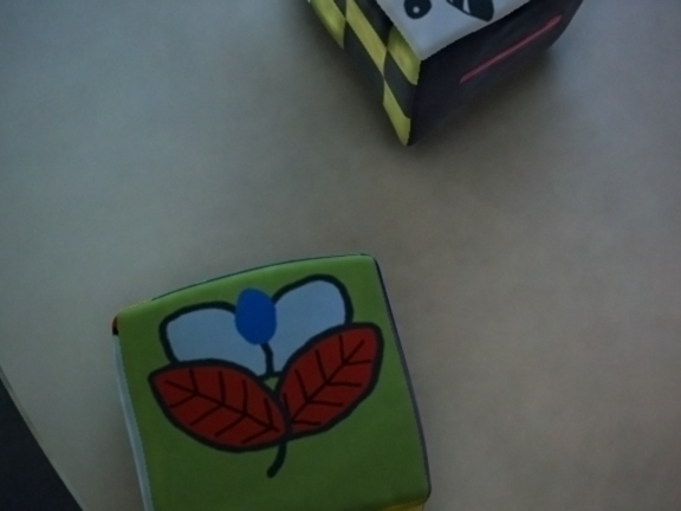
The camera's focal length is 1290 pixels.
1. So how far away from us is the surface at (649, 470) in this picture?
(A) 85 centimeters (B) 45 centimeters
(B)
2. Is the surface at (401, 39) in front of the surface at (644, 234), as seen from the camera?
(A) Yes (B) No
(A)
3. Report the depth value at the surface at (105, 220).
(A) 74 centimeters (B) 47 centimeters (C) 119 centimeters
(B)
4. Find the depth of the surface at (130, 163).
(A) 18 centimeters (B) 77 centimeters (C) 47 centimeters (D) 29 centimeters
(C)
5. How far away does the surface at (442, 263) sit from the point where this was shot?
(A) 84 centimeters (B) 46 centimeters
(B)
